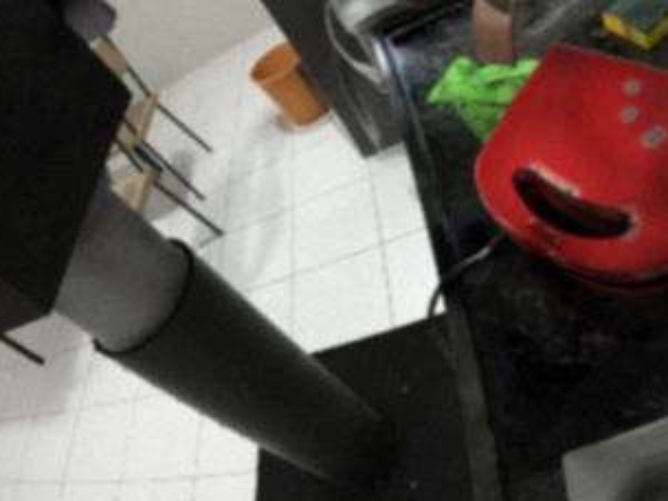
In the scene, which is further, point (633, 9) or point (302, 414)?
point (302, 414)

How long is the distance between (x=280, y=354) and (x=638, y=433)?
1.431ft

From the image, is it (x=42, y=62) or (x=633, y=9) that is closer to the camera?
(x=42, y=62)

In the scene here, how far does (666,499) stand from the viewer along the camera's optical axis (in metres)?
0.35

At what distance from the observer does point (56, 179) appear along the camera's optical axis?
362mm

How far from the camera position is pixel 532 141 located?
1.376 feet

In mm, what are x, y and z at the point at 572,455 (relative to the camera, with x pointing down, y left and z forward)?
(148, -178, 330)

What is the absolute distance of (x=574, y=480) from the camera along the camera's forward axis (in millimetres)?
318

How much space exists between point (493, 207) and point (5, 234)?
0.38 m

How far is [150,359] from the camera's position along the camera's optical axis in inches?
19.76

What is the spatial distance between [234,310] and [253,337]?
0.04 meters

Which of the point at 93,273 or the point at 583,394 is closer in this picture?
the point at 583,394

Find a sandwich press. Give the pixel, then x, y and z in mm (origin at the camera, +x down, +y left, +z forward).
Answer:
(642,130), at (-87, -251, 354)

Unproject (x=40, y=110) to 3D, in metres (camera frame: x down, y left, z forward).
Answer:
(-0.116, 0.242, 0.365)

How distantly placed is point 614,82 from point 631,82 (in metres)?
0.02

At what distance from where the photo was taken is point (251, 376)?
0.59 metres

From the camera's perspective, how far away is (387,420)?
0.95 meters

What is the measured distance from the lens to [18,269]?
30.3 cm
